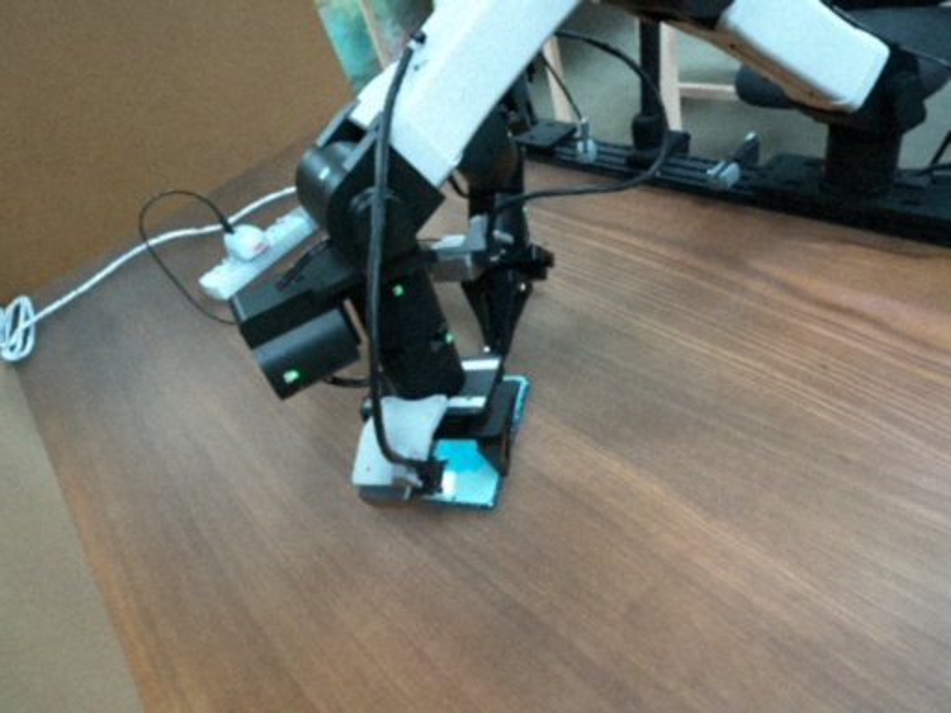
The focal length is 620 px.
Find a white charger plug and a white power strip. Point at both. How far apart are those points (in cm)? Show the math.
White charger plug: at (247, 238), depth ~ 87.2 cm
White power strip: at (225, 285), depth ~ 87.2 cm
Difference in the image plane ~ 7.3 cm
Depth difference = 87.2 - 87.2 = 0.0 cm
Total distance = sqrt(difference in the image plane**2 + depth difference**2) = sqrt(7.3**2 + 0.0**2) = 7.3 cm
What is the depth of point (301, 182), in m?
0.375
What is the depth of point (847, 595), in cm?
38.1
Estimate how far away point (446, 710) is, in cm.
39.8
